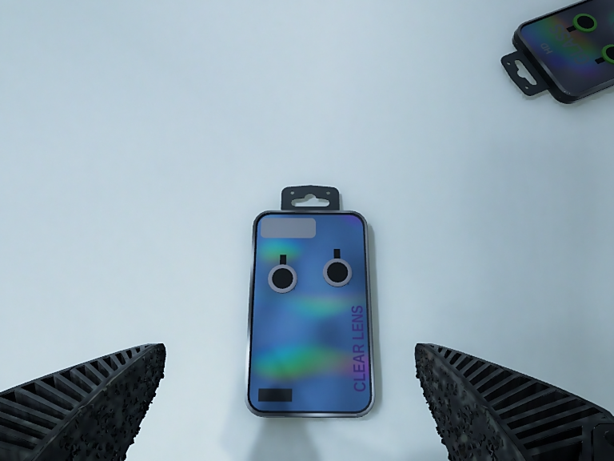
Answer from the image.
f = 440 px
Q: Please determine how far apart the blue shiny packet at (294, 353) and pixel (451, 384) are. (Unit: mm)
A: 90 mm
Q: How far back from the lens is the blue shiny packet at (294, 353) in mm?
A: 189 mm
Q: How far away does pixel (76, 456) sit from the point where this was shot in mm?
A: 93 mm
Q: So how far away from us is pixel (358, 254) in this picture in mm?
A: 204 mm
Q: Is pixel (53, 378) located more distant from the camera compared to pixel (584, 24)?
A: no
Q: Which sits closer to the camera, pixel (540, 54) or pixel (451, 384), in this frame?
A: pixel (451, 384)
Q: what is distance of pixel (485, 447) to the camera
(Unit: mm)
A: 94 mm
